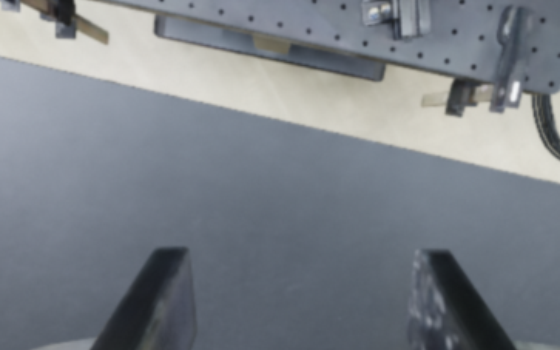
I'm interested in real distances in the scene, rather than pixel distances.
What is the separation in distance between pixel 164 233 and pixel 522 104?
3.682ft

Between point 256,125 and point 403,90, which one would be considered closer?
point 256,125

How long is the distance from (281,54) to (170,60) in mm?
292

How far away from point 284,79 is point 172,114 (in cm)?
76.8

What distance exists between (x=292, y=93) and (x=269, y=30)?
0.759m

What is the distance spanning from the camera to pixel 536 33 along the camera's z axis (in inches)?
18.80

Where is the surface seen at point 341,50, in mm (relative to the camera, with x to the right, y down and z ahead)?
(66, -130, 483)

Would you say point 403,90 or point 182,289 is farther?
point 403,90

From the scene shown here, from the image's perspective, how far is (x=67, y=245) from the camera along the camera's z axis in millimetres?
506

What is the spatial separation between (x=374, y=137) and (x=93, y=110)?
89.0cm

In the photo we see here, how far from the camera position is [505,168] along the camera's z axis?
1.266m

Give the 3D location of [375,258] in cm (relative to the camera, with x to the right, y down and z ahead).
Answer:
(11.3, 9.9, 51.5)

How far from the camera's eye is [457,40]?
1.564ft

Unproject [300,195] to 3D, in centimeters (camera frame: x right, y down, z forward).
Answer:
(2.3, 2.4, 50.2)

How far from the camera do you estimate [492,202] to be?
0.508 metres

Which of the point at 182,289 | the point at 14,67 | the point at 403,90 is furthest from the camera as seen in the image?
the point at 403,90

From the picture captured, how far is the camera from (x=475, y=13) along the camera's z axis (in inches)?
18.64

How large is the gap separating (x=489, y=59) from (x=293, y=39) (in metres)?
0.210

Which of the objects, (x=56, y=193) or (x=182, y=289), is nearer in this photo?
(x=182, y=289)

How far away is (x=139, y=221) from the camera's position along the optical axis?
1.651 feet

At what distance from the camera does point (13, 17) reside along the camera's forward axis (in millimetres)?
1188

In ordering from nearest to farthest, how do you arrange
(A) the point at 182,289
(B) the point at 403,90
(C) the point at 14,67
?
(A) the point at 182,289 → (C) the point at 14,67 → (B) the point at 403,90

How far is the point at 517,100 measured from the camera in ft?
1.489
